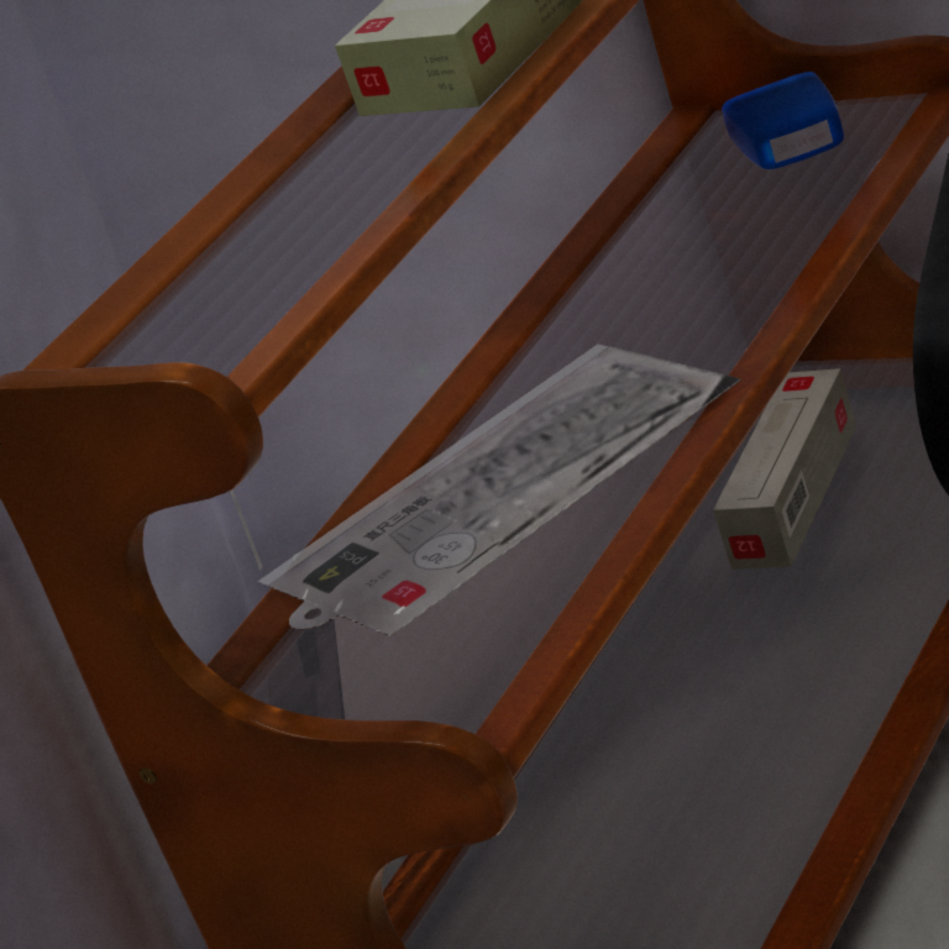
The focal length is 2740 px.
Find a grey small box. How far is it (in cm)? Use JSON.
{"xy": [775, 493], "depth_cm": 114.8}
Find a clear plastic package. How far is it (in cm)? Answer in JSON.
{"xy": [540, 450], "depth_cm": 100.6}
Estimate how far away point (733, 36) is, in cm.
122.1
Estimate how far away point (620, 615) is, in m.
0.910
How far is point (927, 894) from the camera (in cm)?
98.7
